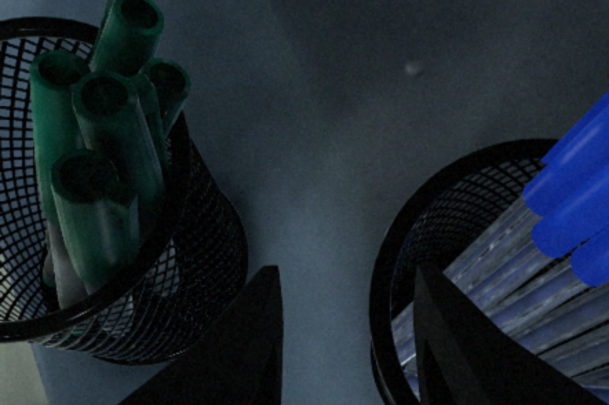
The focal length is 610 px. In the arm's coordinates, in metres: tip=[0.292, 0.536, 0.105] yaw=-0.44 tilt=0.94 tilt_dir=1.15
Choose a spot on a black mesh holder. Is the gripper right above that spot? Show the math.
Black mesh holder: at (389, 269)
Spot straight below the gripper: (353, 352)
Offset right in the image ≈ 0.010 m
Offset up in the image ≈ 0.010 m
Image right, in the arm's axes = (cos(yaw), sin(yaw)) = (cos(-0.44), sin(-0.44)) = (0.905, -0.426)
Image up, in the arm's axes = (-sin(yaw), cos(yaw)) = (0.426, 0.905)
Move = offset right × image right + offset up × image up = 0.010 × (0.905, -0.426) + 0.010 × (0.426, 0.905) = (0.013, 0.005) m
Target = tip + move = (0.292, 0.536) + (0.013, 0.005) = (0.305, 0.541) m
Distance to move = √(0.013² + 0.005²) = 0.014 m
Lined up (within 0.02 m)? 0.014 < 0.02, so yes
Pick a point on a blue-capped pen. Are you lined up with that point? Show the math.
Blue-capped pen: at (577, 320)
Spot straight below the gripper: (353, 352)
Offset right in the image ≈ 0.061 m
Offset up in the image ≈ 0.000 m
Image right, in the arm's axes = (cos(yaw), sin(yaw)) = (cos(-0.44), sin(-0.44)) = (0.905, -0.426)
Image up, in the arm's axes = (-sin(yaw), cos(yaw)) = (0.426, 0.905)
Move = offset right × image right + offset up × image up = 0.061 × (0.905, -0.426) + 0.000 × (0.426, 0.905) = (0.055, -0.026) m
Target = tip + move = (0.292, 0.536) + (0.055, -0.026) = (0.347, 0.510) m
Distance to move = √(0.055² + (-0.026)²) = 0.061 m
Lined up (within 0.02 m)? 0.061 ≥ 0.02, so no
